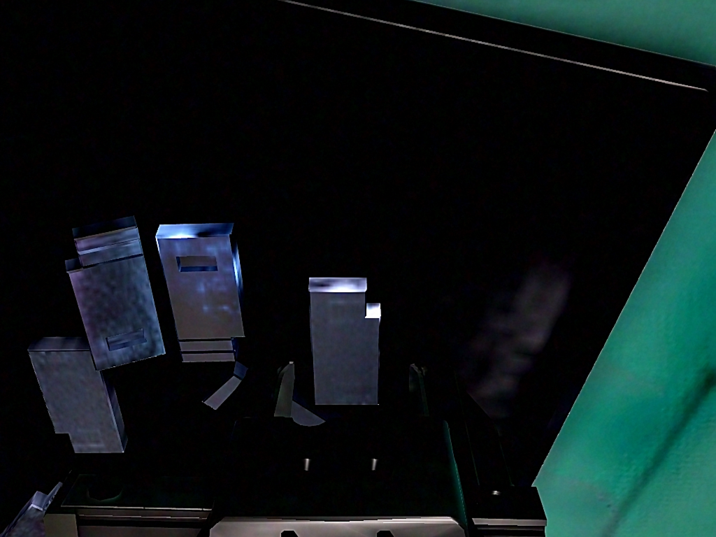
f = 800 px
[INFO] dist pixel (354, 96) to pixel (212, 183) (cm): 4.1
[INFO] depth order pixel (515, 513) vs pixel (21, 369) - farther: pixel (21, 369)
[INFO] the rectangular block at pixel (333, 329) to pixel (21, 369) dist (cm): 9.3
